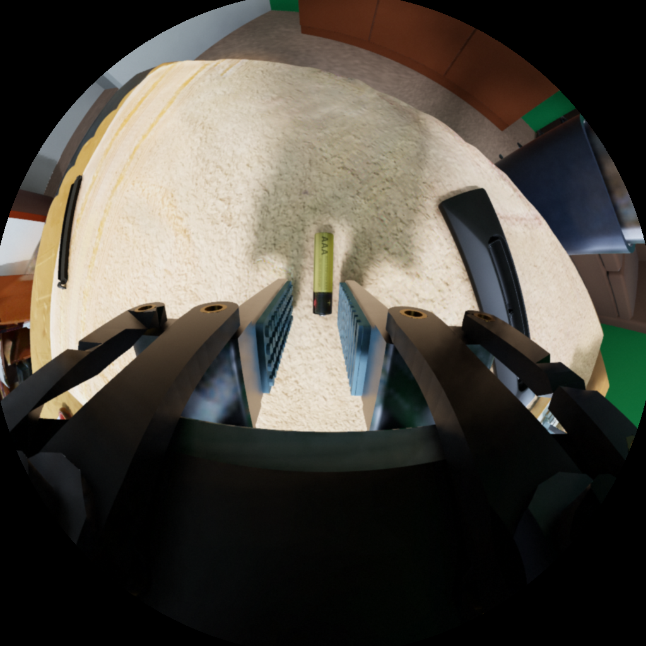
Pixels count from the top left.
Question: In this picture, how far from the camera is the green battery located at (x=326, y=238), in millimetres?
Answer: 110

Question: What's the depth of the long black slab located at (x=496, y=298) in this frame, in millimetres?
Answer: 113

Question: What's the distance between the long black slab located at (x=496, y=298) and the green battery located at (x=326, y=238), in millimetres?
Answer: 110

Question: whether point (x=358, y=134) is farther from the viewer than point (x=419, y=394)
Answer yes or no.
Answer: Yes

Question: How far is point (x=216, y=222) from where the picture was taken, in millimetres?
Answer: 117

Question: What's the camera's distance to point (x=199, y=152), in millimetres?
Answer: 108

